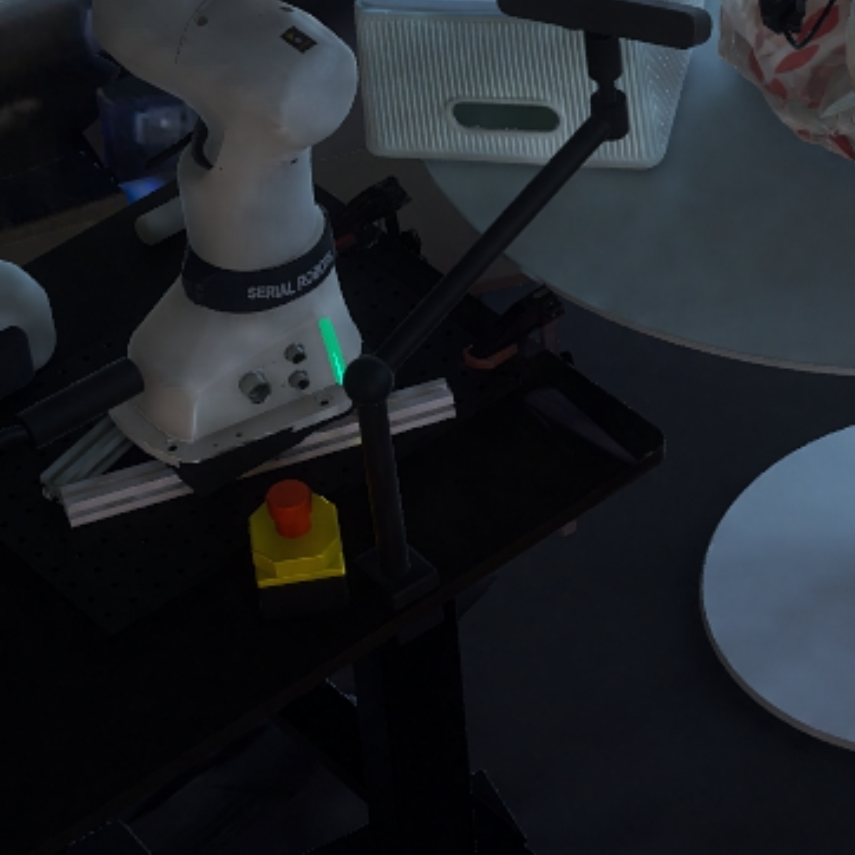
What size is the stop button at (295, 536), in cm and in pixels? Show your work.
True size ≈ 11.3 cm
Edge pixels: (287, 479), (306, 613)
Apparent size = √((306 - 287)² + (613 - 479)²) = 135 px
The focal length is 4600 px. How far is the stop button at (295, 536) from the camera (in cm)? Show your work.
Distance = focal length × true size / apparent size = 4600 × 11.3 / 135 = 385.0 cm
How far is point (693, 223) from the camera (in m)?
4.125
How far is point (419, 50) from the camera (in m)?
4.157
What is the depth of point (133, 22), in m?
3.724
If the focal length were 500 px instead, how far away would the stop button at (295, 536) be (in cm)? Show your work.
Distance = focal length × true size / apparent size = 500 × 11.3 / 135 = 41.9 cm
